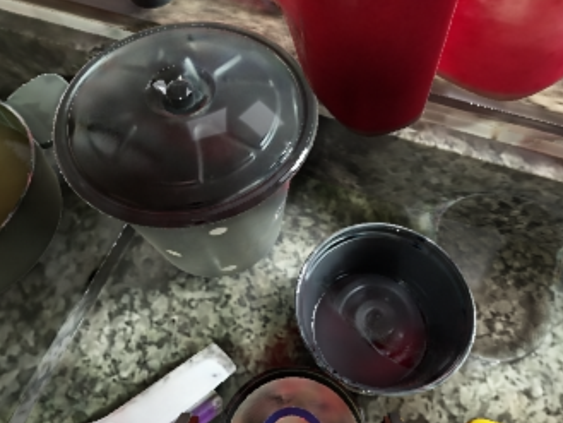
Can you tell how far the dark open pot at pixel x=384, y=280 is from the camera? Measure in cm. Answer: 42.8 cm.
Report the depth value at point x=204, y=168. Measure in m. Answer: 0.298 m.
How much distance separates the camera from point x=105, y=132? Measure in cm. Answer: 31.3 cm.
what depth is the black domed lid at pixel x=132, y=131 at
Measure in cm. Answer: 30.8 cm.
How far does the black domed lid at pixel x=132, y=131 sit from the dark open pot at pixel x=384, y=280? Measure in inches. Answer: 10.1 in.
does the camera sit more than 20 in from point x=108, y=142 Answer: No.
